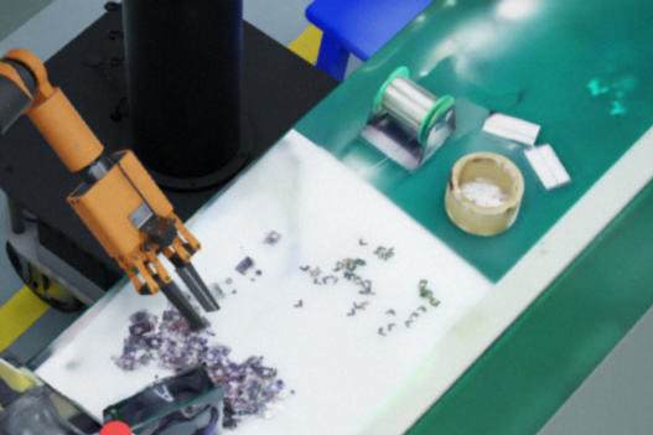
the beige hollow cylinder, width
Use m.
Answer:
about 0.09 metres
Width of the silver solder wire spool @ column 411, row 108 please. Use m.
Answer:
about 0.11 metres
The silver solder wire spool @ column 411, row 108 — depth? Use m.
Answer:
about 2.20 metres
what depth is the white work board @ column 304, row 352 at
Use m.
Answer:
about 2.08 metres
